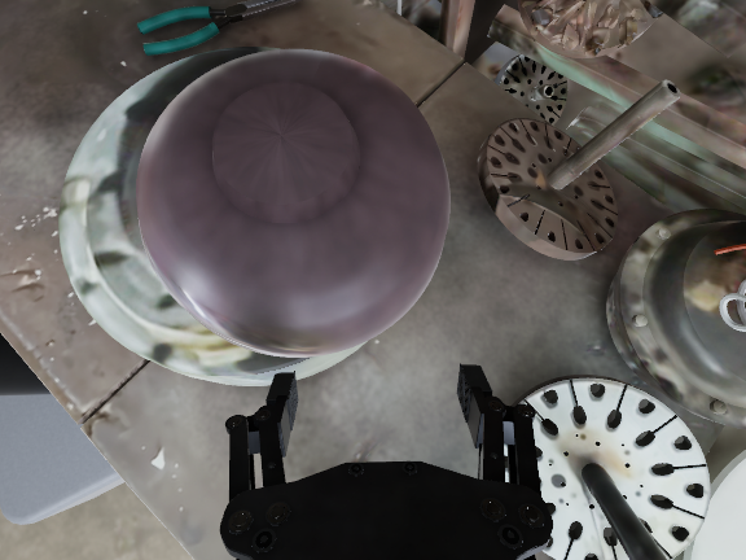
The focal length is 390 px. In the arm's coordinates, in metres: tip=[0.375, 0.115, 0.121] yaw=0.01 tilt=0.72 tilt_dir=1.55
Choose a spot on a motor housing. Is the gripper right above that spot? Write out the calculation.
Motor housing: at (701, 307)
Going straight down, the gripper lands at: (370, 382)
Error right in the picture ~ 0.219 m
Error up in the picture ~ 0.040 m
Picture right, in the arm's axes = (cos(yaw), sin(yaw)) = (cos(0.01), sin(0.01)) = (1.000, 0.010)
Picture up, in the arm's axes = (-sin(yaw), cos(yaw)) = (-0.010, 1.000)
Move = error right * picture right + error up * picture up = 0.219 * (1.000, 0.010) + 0.040 * (-0.010, 1.000) = (0.219, 0.042) m
Goal = tip + move = (0.375, 0.115) + (0.219, 0.042) = (0.594, 0.157) m
Length of the move = sqrt(0.219**2 + 0.042**2) = 0.223 m
Lined up (within 0.02 m)? 0.223 >= 0.02, so no
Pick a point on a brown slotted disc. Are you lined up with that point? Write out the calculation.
Brown slotted disc: at (573, 218)
Going straight down, the gripper lands at: (370, 382)
Error right in the picture ~ 0.172 m
Error up in the picture ~ 0.125 m
Picture right, in the arm's axes = (cos(yaw), sin(yaw)) = (cos(0.01), sin(0.01)) = (1.000, 0.010)
Picture up, in the arm's axes = (-sin(yaw), cos(yaw)) = (-0.010, 1.000)
Move = error right * picture right + error up * picture up = 0.172 * (1.000, 0.010) + 0.125 * (-0.010, 1.000) = (0.171, 0.127) m
Goal = tip + move = (0.375, 0.115) + (0.171, 0.127) = (0.546, 0.242) m
Length of the move = sqrt(0.171**2 + 0.127**2) = 0.213 m
Lined up (within 0.02 m)? 0.213 >= 0.02, so no
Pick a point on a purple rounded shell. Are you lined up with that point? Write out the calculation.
Purple rounded shell: at (264, 174)
Going straight down, the gripper lands at: (370, 382)
Error right in the picture ~ -0.047 m
Error up in the picture ~ 0.089 m
Picture right, in the arm's axes = (cos(yaw), sin(yaw)) = (cos(0.01), sin(0.01)) = (1.000, 0.010)
Picture up, in the arm's axes = (-sin(yaw), cos(yaw)) = (-0.010, 1.000)
Move = error right * picture right + error up * picture up = -0.047 * (1.000, 0.010) + 0.089 * (-0.010, 1.000) = (-0.048, 0.089) m
Goal = tip + move = (0.375, 0.115) + (-0.048, 0.089) = (0.327, 0.204) m
Length of the move = sqrt((-0.048)**2 + 0.089**2) = 0.101 m
Lined up (within 0.02 m)? 0.101 >= 0.02, so no
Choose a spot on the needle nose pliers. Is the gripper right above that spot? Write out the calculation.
Needle nose pliers: at (266, 7)
Going straight down, the gripper lands at: (370, 382)
Error right in the picture ~ -0.096 m
Error up in the picture ~ 0.391 m
Picture right, in the arm's axes = (cos(yaw), sin(yaw)) = (cos(0.01), sin(0.01)) = (1.000, 0.010)
Picture up, in the arm's axes = (-sin(yaw), cos(yaw)) = (-0.010, 1.000)
Move = error right * picture right + error up * picture up = -0.096 * (1.000, 0.010) + 0.391 * (-0.010, 1.000) = (-0.100, 0.390) m
Goal = tip + move = (0.375, 0.115) + (-0.100, 0.390) = (0.275, 0.505) m
Length of the move = sqrt((-0.100)**2 + 0.390**2) = 0.403 m
Lined up (within 0.02 m)? 0.403 >= 0.02, so no
